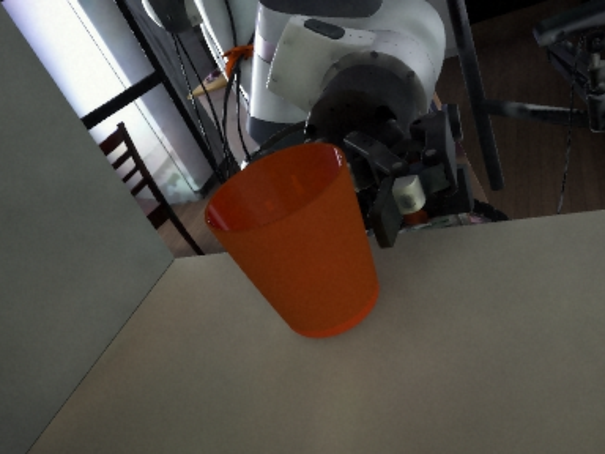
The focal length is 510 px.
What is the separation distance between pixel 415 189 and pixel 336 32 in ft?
0.587

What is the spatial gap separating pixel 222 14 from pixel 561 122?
26.58 inches

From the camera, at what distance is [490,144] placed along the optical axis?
3.856 feet

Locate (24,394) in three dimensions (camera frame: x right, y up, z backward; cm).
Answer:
(-16.4, -9.9, -30.3)

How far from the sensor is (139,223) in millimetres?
394

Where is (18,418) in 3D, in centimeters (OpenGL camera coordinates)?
(-16.5, -11.1, -29.9)

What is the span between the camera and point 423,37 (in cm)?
43.4

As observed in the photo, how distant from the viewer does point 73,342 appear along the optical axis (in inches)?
13.18

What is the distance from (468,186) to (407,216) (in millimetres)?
53

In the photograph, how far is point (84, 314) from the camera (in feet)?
1.129

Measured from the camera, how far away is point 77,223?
13.69 inches

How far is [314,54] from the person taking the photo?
394 millimetres

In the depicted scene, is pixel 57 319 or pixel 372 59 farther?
pixel 372 59

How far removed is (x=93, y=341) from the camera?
34.8cm

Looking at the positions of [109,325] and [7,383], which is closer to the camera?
[7,383]

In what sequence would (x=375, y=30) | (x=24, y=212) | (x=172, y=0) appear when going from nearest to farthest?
1. (x=24, y=212)
2. (x=375, y=30)
3. (x=172, y=0)

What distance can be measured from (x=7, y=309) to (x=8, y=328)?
11 mm

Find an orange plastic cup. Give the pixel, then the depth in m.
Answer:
[278, 213], 0.299 m
